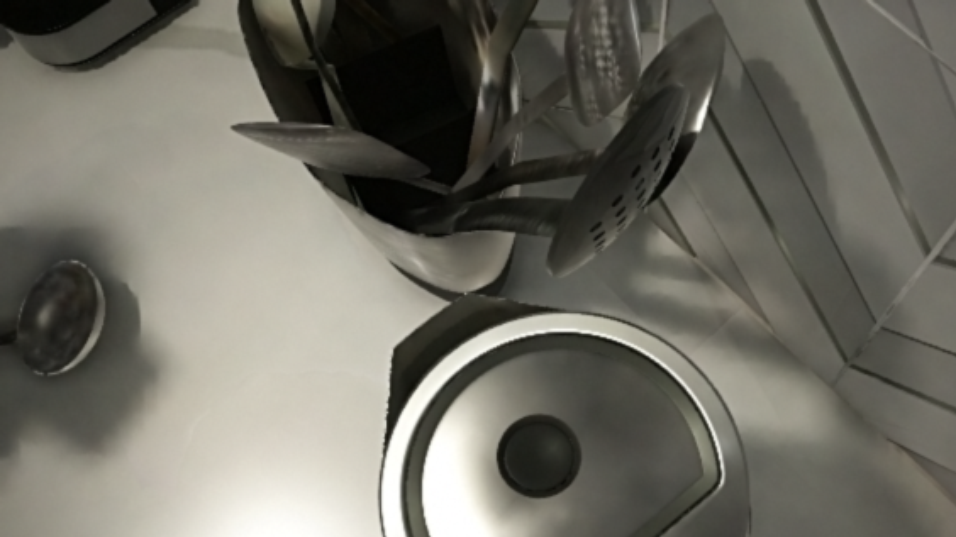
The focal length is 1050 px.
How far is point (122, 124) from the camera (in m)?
0.67
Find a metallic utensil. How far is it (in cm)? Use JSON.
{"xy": [589, 71], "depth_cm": 41.0}
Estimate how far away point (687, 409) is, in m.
0.35
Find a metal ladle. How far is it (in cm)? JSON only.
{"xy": [43, 339], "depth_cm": 62.4}
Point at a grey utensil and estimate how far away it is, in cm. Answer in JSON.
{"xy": [322, 151], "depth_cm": 43.8}
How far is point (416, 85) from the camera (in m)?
0.60
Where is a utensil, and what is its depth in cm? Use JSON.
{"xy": [502, 49], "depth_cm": 49.2}
